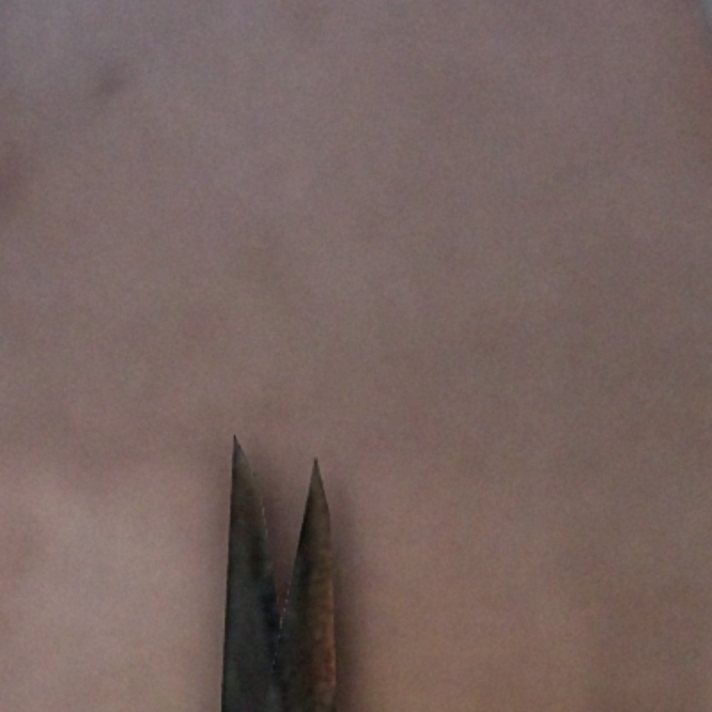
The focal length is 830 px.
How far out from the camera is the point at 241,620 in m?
0.183

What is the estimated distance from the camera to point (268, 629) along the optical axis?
7.23 inches

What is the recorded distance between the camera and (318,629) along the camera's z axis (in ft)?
0.596

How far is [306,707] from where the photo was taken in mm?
182

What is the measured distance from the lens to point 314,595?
0.181 metres

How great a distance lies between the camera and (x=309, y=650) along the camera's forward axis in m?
0.182
